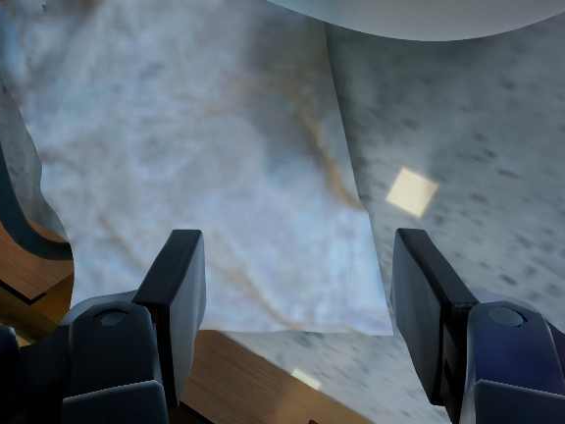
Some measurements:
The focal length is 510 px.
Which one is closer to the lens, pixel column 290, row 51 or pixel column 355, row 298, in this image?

pixel column 290, row 51

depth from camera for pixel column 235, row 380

approx. 146.7 centimeters

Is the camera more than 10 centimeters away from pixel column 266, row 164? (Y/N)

Y

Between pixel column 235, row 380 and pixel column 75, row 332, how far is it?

approx. 147.1 centimeters

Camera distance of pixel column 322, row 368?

approx. 18.3 centimeters

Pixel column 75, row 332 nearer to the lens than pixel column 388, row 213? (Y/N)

Y

